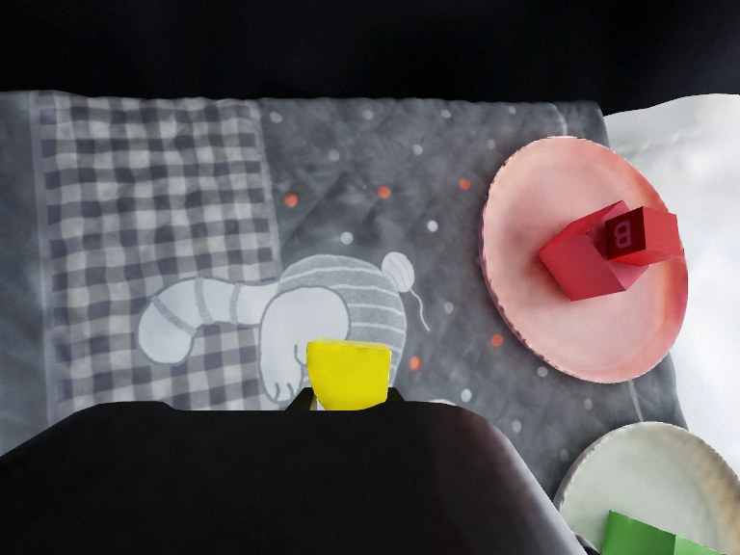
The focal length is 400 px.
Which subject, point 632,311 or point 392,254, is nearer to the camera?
point 392,254

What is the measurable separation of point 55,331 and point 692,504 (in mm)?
469

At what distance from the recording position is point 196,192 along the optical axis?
10.35 inches

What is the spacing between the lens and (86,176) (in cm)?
24.5

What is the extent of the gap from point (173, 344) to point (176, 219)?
7.9 cm

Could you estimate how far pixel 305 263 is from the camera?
10.86 inches

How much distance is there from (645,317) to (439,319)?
19.0cm

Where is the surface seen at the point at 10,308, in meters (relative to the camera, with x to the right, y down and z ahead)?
(-0.199, 0.017, 0.223)

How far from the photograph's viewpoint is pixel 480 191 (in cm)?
32.8

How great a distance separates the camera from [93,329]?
23.1cm

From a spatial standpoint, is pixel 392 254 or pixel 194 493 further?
pixel 392 254

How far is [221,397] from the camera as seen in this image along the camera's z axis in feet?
0.796

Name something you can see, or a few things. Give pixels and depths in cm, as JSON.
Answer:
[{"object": "red cube", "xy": [570, 247], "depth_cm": 29.9}, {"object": "yellow quarter round block", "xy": [333, 365], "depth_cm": 13.5}, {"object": "small red block", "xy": [632, 239], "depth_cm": 26.6}]

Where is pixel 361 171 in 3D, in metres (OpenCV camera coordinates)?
(-0.006, -0.079, 0.300)

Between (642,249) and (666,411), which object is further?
(666,411)

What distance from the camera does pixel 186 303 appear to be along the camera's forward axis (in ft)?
0.806

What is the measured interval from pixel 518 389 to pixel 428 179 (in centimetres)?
17.4

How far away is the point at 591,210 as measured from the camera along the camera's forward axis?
0.357 meters
